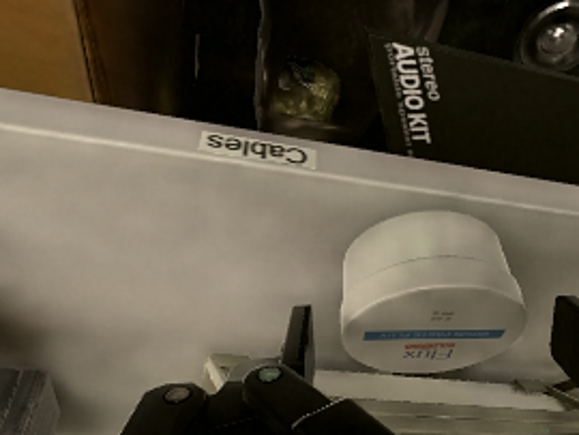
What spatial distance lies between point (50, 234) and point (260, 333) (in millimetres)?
97

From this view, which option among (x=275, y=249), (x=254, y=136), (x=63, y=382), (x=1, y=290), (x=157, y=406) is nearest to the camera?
(x=157, y=406)

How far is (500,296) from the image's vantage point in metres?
0.139

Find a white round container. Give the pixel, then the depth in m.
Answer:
[434,234], 0.150 m

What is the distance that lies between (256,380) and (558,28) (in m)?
0.370

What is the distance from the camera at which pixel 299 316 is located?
0.141 metres

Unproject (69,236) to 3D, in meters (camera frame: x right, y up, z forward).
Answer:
(-0.073, -0.007, 0.178)

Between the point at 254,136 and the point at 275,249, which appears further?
the point at 275,249

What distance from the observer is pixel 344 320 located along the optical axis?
0.158 meters

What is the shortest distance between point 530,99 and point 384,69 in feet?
0.365

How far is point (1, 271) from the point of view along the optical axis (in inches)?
7.67

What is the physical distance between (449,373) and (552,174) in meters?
0.199

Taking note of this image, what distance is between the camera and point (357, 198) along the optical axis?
0.513ft

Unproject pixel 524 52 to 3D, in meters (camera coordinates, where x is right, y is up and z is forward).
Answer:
(0.188, 0.132, 0.365)

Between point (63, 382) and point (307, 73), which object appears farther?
point (307, 73)

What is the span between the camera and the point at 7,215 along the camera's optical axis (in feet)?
0.558

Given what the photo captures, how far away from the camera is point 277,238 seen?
17.4 centimetres

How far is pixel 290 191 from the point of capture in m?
0.156
